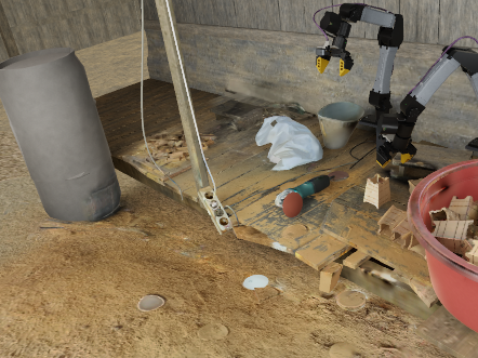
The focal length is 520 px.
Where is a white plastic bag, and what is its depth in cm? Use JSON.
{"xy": [304, 150], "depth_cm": 249.7}
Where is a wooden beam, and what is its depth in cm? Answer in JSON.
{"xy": [167, 29], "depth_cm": 194.1}
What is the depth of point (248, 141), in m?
2.90
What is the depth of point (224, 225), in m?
2.19
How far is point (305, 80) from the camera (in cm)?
301.8
